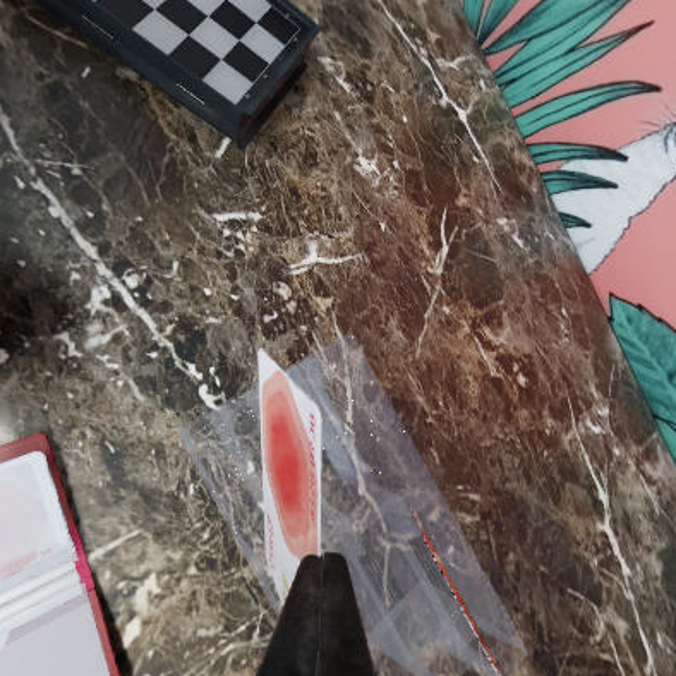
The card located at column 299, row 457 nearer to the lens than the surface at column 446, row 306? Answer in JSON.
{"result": true}
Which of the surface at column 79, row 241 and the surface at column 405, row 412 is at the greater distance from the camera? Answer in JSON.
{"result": "surface at column 405, row 412"}
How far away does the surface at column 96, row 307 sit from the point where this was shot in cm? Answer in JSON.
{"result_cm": 24.2}
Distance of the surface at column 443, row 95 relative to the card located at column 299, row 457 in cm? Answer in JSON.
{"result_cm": 47.2}
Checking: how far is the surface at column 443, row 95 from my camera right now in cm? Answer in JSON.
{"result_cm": 42.3}
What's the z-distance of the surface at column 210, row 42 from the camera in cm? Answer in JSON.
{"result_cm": 27.6}
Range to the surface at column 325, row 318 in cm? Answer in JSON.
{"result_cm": 30.6}
